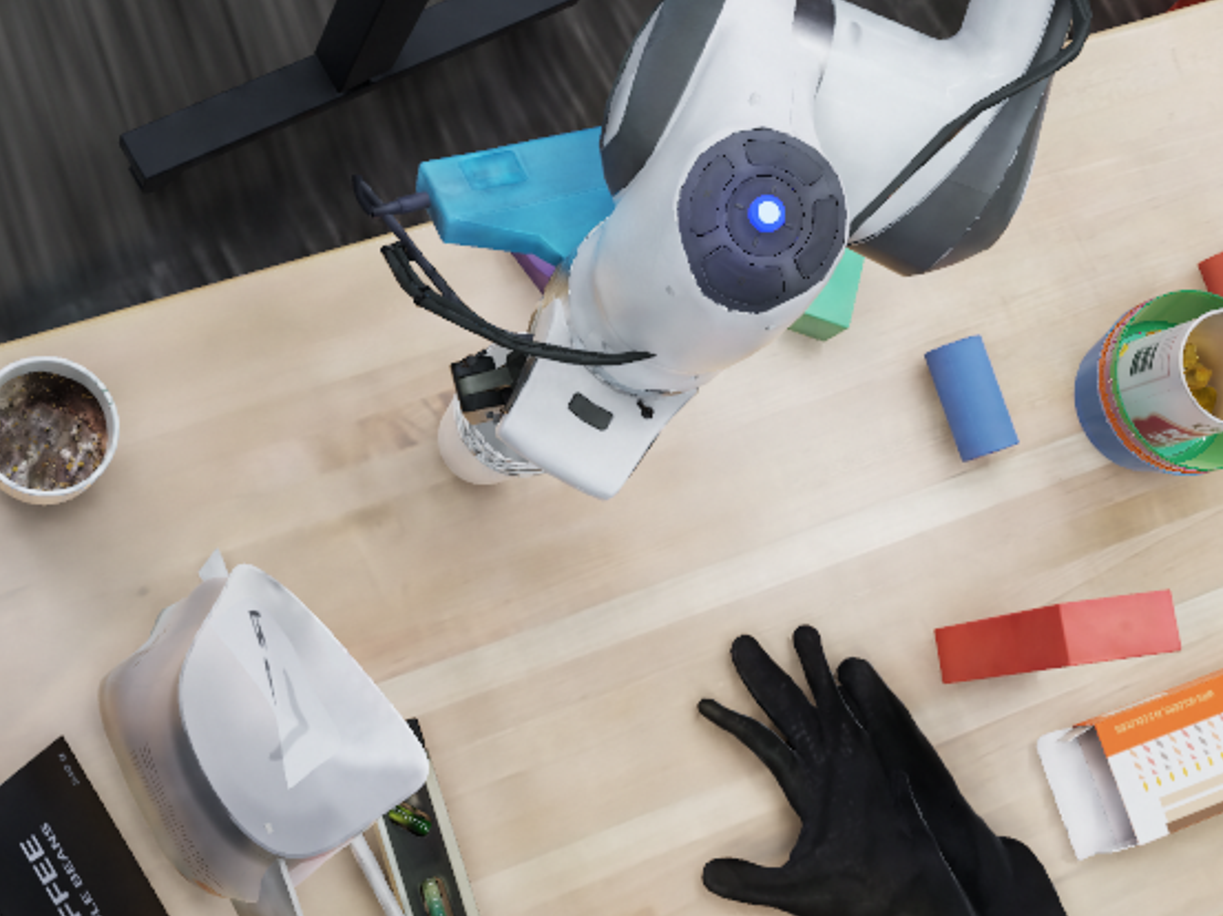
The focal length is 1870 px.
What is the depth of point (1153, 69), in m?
1.329
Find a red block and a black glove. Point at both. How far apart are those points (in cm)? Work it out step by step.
Red block: pixel (1151, 613), depth ≈ 108.9 cm
Black glove: pixel (918, 857), depth ≈ 115.7 cm
Gap across the image ≈ 19.4 cm
Depth gap = 115.7 - 108.9 = 6.8 cm
Straight-line distance = √(gap across the image² + depth gap²) = √(19.4² + 6.8²) = 20.6 cm
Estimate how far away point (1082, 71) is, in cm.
131.6
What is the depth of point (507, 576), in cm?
116.2
